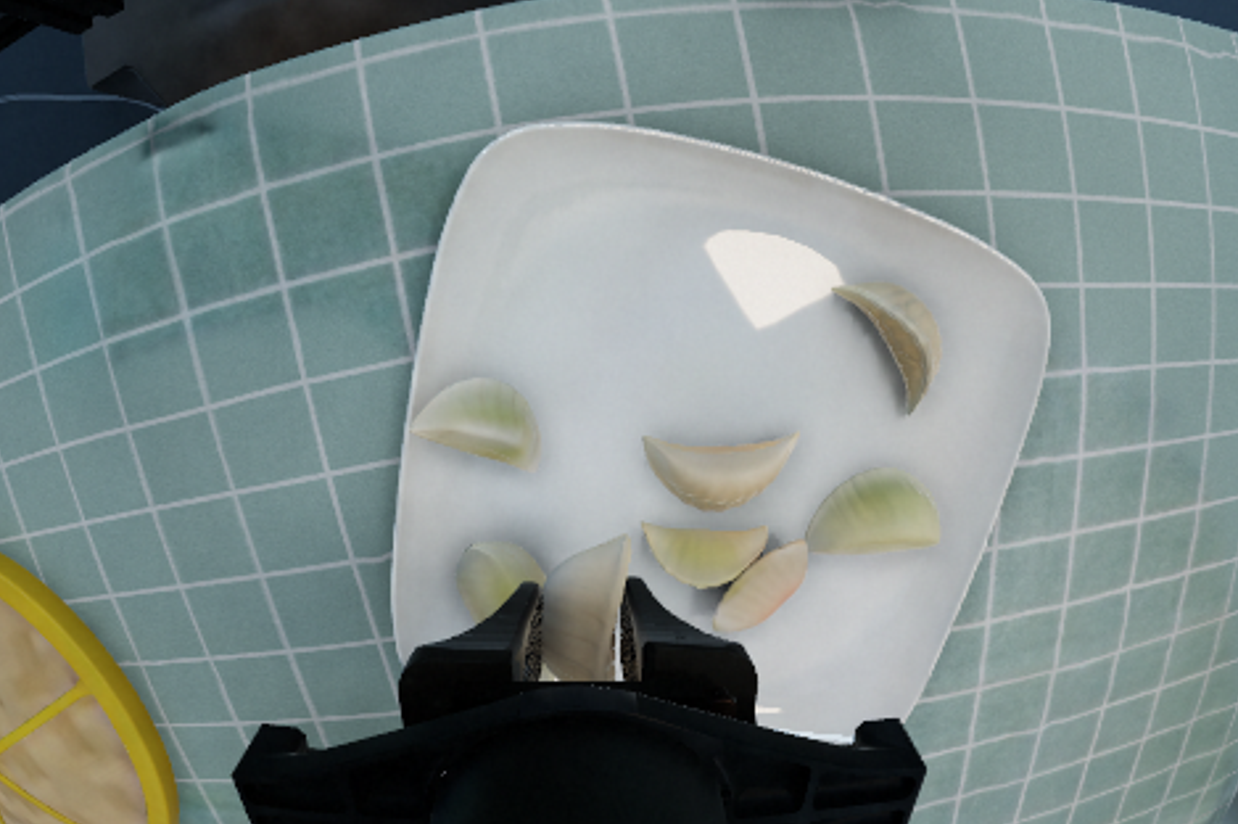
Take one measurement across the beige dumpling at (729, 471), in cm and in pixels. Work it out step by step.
Physical span ≈ 4.7 cm
Edges: (655, 474), (781, 470)
Span in pixels = √((781 - 655)² + (474 - 470)²) = 126 px
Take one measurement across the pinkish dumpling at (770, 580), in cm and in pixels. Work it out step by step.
Physical span ≈ 4.7 cm
Edges: (720, 631), (807, 544)
Span in pixels = √((807 - 720)² + (631 - 544)²) = 123 px
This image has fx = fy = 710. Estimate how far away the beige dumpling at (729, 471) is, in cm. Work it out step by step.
Depth = focal length · physical span / span in pixels = 710 · 4.7 / 126 = 26.5 cm
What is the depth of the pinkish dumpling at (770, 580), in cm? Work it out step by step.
Depth = focal length · physical span / span in pixels = 710 · 4.7 / 123 = 27.1 cm
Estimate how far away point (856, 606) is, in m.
0.292
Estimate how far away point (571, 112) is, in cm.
22.8
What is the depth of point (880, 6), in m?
0.208
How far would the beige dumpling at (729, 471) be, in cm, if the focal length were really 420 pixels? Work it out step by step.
Depth = focal length · physical span / span in pixels = 420 · 4.7 / 126 = 15.7 cm
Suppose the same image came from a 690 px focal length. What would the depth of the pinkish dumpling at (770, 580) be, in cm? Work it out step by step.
Depth = focal length · physical span / span in pixels = 690 · 4.7 / 123 = 26.4 cm
